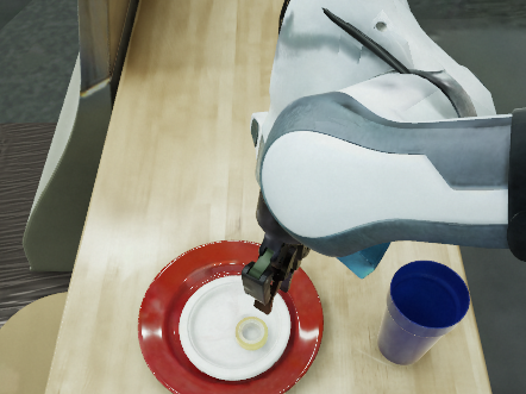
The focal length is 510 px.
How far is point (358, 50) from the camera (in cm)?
35.3
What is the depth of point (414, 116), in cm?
30.8
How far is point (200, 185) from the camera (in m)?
0.88
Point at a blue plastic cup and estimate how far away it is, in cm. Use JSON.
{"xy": [423, 302], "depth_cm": 67.1}
